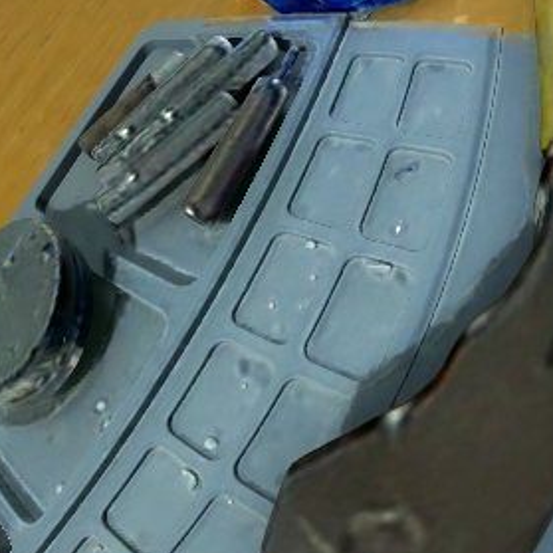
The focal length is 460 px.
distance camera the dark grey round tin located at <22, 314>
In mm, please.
It's about 55 mm away.
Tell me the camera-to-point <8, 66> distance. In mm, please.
116 mm, roughly.
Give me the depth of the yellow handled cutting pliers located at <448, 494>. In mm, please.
The yellow handled cutting pliers located at <448, 494> sits about 30 mm away.
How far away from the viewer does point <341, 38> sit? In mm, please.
The depth is 64 mm.
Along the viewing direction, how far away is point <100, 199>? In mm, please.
Roughly 62 mm from the viewpoint.
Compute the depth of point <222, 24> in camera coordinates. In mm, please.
It's about 74 mm away.
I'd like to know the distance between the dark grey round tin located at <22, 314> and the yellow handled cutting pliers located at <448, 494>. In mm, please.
It's about 53 mm.
